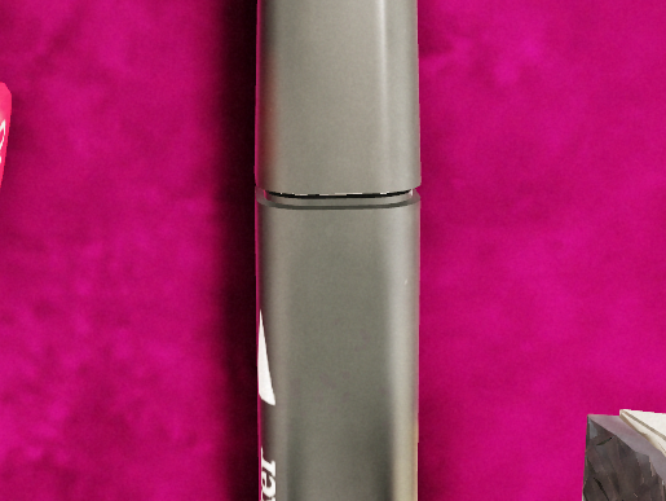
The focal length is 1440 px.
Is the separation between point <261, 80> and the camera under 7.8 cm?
No.

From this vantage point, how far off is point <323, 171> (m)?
0.122 m.

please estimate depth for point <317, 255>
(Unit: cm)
12.4 cm.

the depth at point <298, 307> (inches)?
4.9 in.

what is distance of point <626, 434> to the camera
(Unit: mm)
98 mm.

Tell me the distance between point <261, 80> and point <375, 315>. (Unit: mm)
22 mm.

